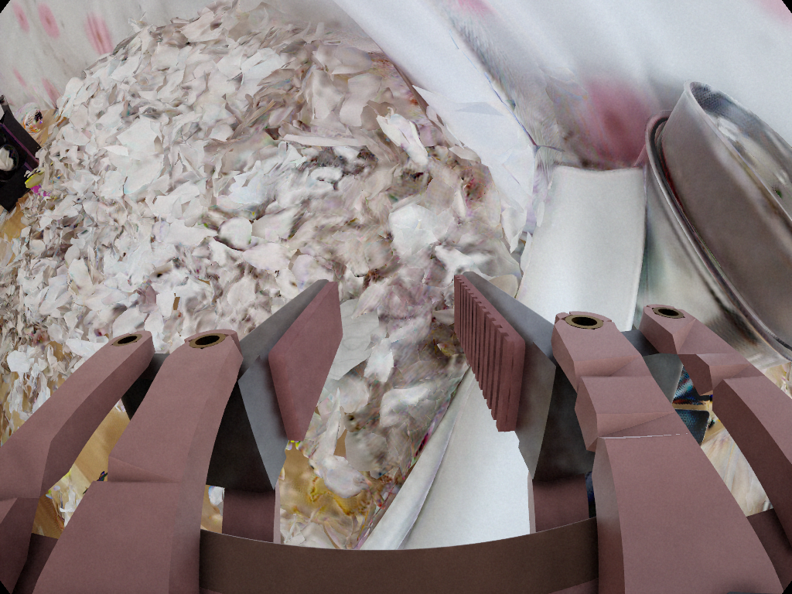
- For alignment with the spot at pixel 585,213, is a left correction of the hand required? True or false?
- false
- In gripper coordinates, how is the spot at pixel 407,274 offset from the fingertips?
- 0.2 inches right; 0.1 inches up; 1.7 inches forward
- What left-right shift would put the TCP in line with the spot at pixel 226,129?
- 3.7 inches left
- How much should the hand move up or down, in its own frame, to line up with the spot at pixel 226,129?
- 3.2 inches up
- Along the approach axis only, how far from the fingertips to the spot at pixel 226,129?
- 2.6 inches
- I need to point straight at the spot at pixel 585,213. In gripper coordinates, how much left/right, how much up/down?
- 3.8 inches right; 1.3 inches up
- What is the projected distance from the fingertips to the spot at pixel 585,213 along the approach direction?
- 1.9 inches
